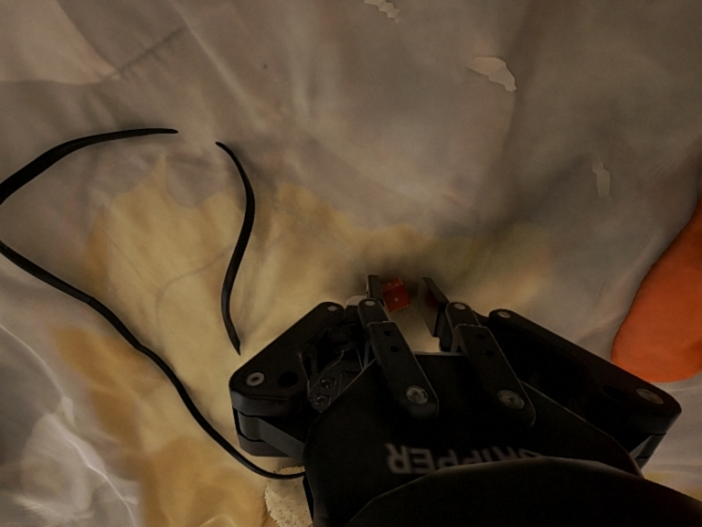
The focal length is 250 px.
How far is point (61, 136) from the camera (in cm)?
13.9
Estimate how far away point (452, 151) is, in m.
0.135
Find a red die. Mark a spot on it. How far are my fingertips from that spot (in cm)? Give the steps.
Where the fingertips would meet: at (398, 289), depth ≈ 16.7 cm
Red die: at (396, 301), depth ≈ 16.5 cm
Forward = object depth - fingertip depth = 16.5 - 16.7 = -0.2 cm
Right of the fingertips ≈ -0.1 cm
Down from the fingertips ≈ 0.8 cm
Total distance = sqrt(forward^2 + right^2 + down^2) = sqrt((-0.2)^2 + (-0.1)^2 + 0.8^2) = 0.8 cm
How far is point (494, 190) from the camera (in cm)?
14.4
